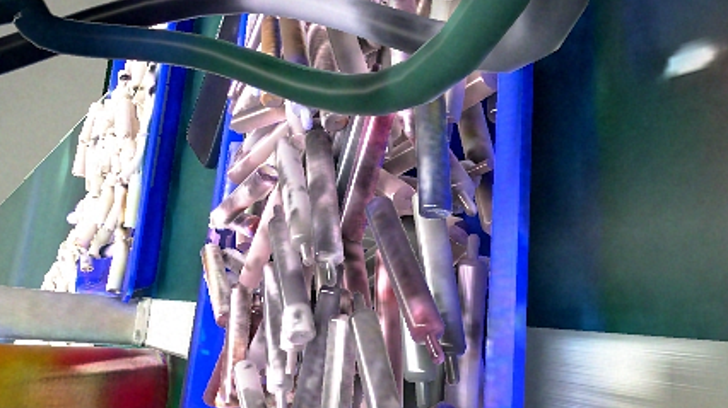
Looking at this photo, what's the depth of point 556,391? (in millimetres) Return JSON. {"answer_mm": 198}
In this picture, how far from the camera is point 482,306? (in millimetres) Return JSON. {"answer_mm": 207}
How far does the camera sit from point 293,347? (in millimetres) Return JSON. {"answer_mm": 255}
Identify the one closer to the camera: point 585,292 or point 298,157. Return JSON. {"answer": "point 585,292"}
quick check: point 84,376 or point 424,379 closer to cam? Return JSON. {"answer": "point 424,379"}
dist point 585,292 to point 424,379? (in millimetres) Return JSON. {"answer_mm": 59}
